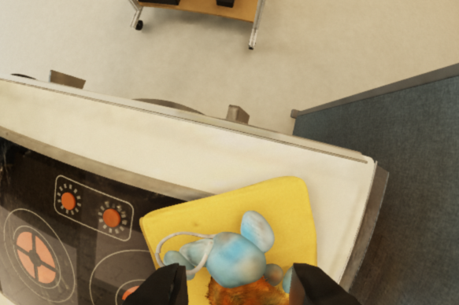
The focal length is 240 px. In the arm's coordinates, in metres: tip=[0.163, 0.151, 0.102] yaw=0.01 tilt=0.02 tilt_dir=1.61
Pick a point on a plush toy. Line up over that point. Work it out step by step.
Plush toy: at (235, 276)
Going straight down, the gripper lands at: (236, 273)
Gap right in the image: about 0.000 m
Gap up in the image: about -0.002 m
Image right, in the arm's axes = (cos(yaw), sin(yaw)) = (cos(0.01), sin(0.01)) = (1.000, 0.010)
Image up, in the arm's axes = (-sin(yaw), cos(yaw)) = (-0.010, 1.000)
Move = gap right * image right + gap up * image up = 0.000 * (1.000, 0.010) + (-0.002) * (-0.010, 1.000) = (0.000, -0.002) m
New position = tip + move = (0.163, 0.151) + (0.000, -0.002) = (0.163, 0.149) m
Length of the move = sqrt(0.000^2 + (-0.002)^2) = 0.002 m
Lined up before the move (within 0.02 m)? 0.002 < 0.02, so yes
